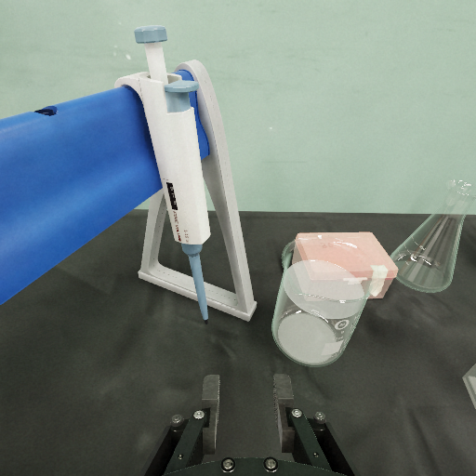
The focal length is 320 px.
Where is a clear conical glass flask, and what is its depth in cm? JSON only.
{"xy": [436, 254], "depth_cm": 41.6}
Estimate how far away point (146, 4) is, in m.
0.60
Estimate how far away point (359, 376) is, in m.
0.34
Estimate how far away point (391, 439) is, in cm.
29.5
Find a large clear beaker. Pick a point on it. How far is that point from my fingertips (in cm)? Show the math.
Where the fingertips would meet: at (246, 391), depth ≈ 17.1 cm
Large clear beaker: at (313, 288), depth ≈ 32.4 cm
Forward = object depth - fingertip depth = 32.4 - 17.1 = 15.3 cm
Right of the fingertips ≈ 7.2 cm
Down from the fingertips ≈ -3.1 cm
Straight-line distance = √(forward² + right² + down²) = √(15.3² + 7.2² + (-3.1)²) = 17.2 cm
